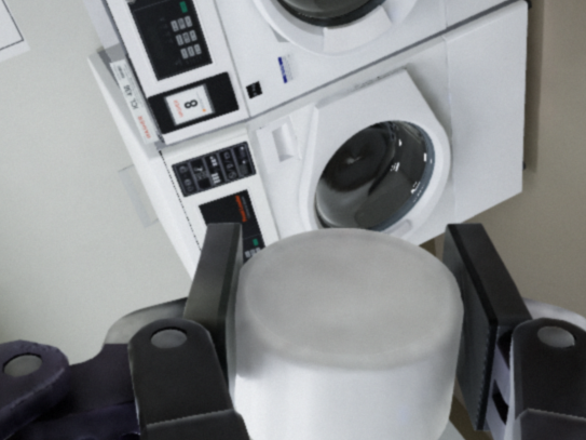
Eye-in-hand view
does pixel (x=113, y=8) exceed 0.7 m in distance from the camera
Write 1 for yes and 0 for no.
1
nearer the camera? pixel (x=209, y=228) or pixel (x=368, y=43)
pixel (x=209, y=228)
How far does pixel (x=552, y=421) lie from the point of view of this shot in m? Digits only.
0.08
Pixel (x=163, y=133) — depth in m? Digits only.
1.71
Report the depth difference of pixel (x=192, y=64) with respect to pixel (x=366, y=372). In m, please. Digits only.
1.52
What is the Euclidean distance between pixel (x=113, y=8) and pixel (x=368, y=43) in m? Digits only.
0.59
